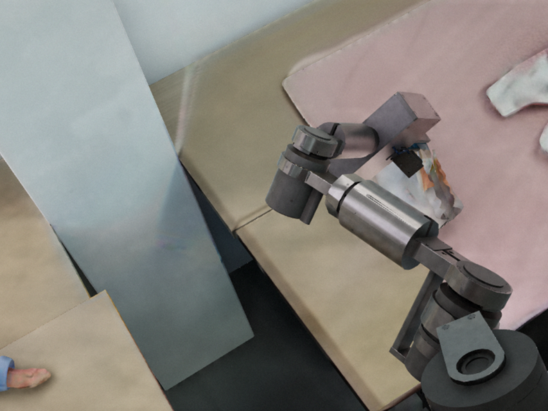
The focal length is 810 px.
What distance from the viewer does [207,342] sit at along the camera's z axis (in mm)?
1986

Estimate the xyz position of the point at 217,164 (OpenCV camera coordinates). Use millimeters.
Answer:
(-102, -75, 1466)

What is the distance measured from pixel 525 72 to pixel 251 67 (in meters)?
0.519

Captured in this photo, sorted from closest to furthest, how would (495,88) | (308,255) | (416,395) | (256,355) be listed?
(308,255) → (495,88) → (416,395) → (256,355)

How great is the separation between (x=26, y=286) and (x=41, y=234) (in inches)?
4.11

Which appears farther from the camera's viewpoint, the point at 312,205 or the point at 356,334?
the point at 356,334

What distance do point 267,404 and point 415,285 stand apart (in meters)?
0.833

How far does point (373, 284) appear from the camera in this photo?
1274 mm

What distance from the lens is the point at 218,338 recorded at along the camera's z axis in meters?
1.999

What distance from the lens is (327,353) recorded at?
1219 mm

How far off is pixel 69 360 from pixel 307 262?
405mm

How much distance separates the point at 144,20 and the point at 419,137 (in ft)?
2.155

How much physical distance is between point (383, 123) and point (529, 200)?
16.18 inches

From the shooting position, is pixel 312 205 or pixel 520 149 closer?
pixel 312 205

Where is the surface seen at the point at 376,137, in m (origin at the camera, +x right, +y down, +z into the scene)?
(0.130, -0.086, 1.019)

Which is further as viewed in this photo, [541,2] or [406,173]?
[541,2]

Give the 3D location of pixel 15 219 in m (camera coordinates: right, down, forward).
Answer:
(-0.462, 0.026, 1.459)

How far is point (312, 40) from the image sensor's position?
1.610m

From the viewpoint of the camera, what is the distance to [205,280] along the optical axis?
5.919ft

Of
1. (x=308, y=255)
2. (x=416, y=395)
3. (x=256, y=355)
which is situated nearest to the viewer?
(x=308, y=255)

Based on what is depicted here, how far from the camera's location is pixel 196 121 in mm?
1536

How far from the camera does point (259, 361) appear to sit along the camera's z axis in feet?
6.706

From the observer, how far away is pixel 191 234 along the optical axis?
1.666 meters
